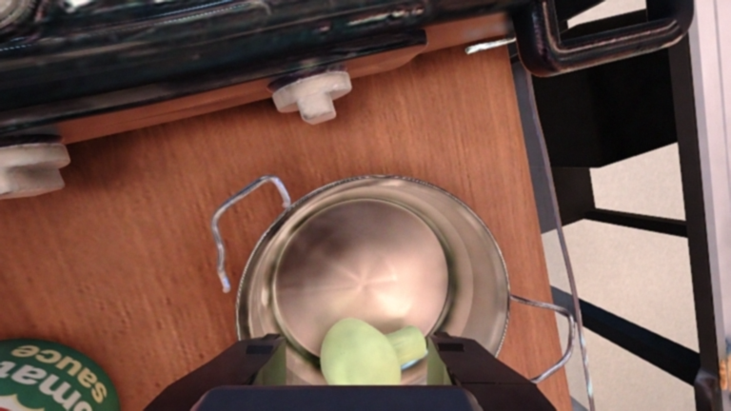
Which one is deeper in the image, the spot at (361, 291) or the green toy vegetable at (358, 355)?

the spot at (361, 291)

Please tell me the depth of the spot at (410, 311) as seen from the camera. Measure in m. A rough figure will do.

0.15 m

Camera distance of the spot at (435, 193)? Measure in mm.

121 mm

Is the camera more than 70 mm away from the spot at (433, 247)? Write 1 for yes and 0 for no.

1

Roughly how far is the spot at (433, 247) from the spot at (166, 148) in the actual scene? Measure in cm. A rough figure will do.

12 cm

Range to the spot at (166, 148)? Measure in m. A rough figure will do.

0.13 m

